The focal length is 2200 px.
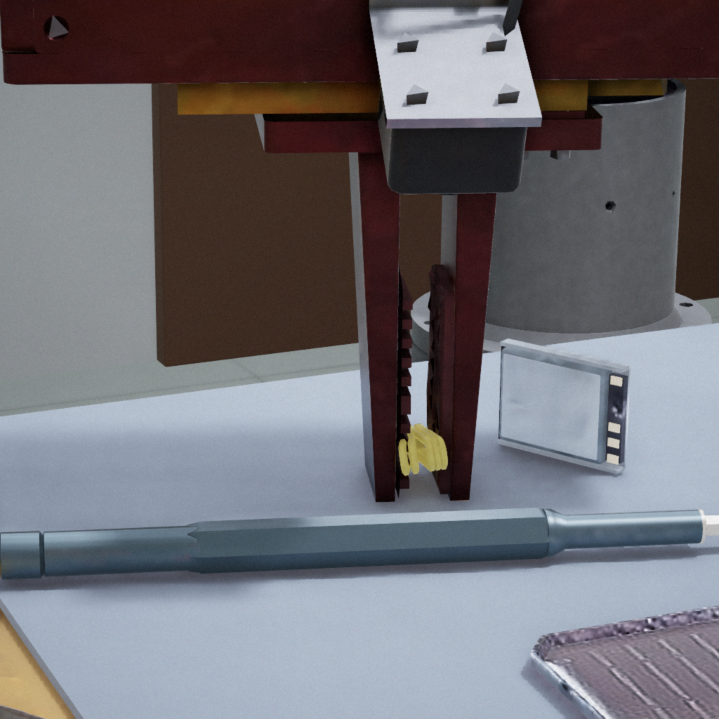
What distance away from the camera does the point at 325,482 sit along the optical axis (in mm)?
458

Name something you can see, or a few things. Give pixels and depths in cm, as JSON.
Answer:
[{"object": "yellow rubber bands", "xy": [432, 456], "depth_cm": 43.9}, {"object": "precision screwdriver", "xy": [335, 547], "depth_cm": 40.9}, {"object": "silver battery", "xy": [594, 416], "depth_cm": 46.2}]

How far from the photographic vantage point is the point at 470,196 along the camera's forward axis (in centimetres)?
42.9

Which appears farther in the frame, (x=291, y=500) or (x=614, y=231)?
(x=614, y=231)

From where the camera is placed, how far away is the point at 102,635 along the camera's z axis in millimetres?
385

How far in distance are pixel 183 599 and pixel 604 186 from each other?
54.9 centimetres

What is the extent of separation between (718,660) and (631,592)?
0.034m

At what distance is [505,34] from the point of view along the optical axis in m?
0.399

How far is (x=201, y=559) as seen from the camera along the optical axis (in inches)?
15.98

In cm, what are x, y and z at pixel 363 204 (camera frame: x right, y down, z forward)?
(0.1, -3.0, 42.8)

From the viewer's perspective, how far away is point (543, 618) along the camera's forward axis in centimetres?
39.4

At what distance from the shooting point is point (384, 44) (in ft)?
1.295

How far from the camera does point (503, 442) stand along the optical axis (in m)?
0.479

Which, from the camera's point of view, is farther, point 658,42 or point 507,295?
point 507,295

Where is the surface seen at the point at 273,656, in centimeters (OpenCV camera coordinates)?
(-1.5, 5.1, 37.8)

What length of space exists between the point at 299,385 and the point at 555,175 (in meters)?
0.418

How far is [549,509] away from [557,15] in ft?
0.305

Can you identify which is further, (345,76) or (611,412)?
(611,412)
